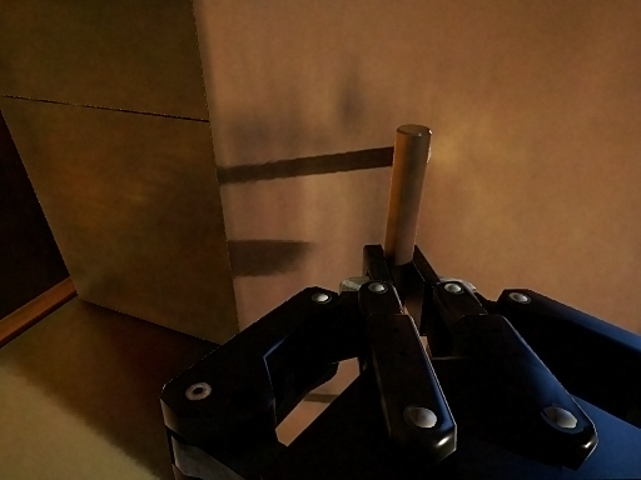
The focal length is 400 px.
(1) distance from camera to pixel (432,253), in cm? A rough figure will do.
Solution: Approximately 18 cm.
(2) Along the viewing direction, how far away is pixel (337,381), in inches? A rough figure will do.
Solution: Somewhere near 10 in.
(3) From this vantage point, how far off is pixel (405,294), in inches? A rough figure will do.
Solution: Somewhere near 6 in.
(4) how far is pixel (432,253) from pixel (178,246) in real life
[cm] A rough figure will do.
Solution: About 54 cm, straight-line.
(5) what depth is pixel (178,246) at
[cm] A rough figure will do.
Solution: 64 cm.
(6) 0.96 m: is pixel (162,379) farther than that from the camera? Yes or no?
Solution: no
